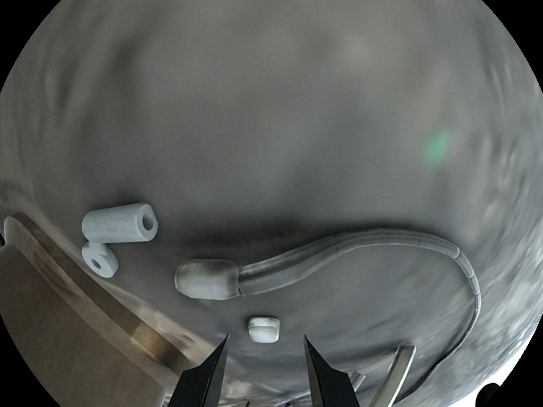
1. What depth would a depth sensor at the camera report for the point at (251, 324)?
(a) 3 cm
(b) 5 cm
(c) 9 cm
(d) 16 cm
c
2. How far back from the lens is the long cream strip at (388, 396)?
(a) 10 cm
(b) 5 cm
a
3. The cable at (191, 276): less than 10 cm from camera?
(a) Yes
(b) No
a
